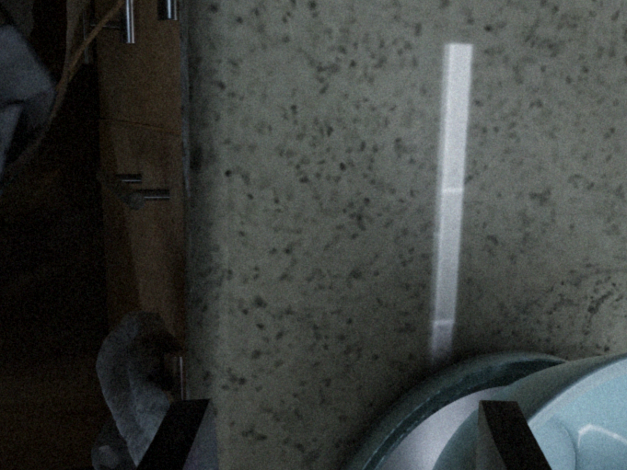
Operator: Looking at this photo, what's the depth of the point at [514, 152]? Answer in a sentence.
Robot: The z-distance from the camera to the point at [514, 152] is 12.8 inches.
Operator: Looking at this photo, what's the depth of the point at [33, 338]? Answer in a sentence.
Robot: The z-distance from the camera to the point at [33, 338] is 42.6 inches.
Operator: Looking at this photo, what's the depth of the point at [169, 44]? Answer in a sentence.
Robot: The z-distance from the camera to the point at [169, 44] is 19.3 inches.
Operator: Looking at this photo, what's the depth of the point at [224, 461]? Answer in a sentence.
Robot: The z-distance from the camera to the point at [224, 461] is 11.8 inches.
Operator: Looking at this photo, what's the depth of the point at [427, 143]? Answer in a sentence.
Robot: The z-distance from the camera to the point at [427, 143] is 12.1 inches.
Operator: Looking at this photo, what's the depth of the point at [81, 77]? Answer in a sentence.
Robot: The z-distance from the camera to the point at [81, 77] is 41.4 inches.
